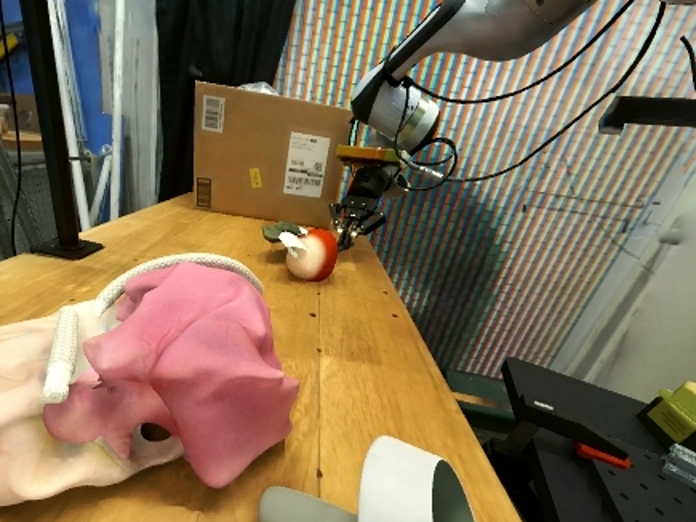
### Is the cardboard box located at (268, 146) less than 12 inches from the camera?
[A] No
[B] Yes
A

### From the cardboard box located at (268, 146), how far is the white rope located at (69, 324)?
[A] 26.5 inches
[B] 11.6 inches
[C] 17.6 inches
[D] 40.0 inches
A

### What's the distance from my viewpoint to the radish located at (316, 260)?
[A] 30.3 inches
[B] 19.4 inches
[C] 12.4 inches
B

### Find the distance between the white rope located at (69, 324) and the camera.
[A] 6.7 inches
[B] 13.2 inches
A

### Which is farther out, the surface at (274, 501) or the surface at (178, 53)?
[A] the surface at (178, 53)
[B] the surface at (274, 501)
A

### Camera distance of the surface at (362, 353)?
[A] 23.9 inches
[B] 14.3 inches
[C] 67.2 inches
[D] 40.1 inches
B

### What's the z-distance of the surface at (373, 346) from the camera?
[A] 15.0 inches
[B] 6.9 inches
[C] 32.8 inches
A

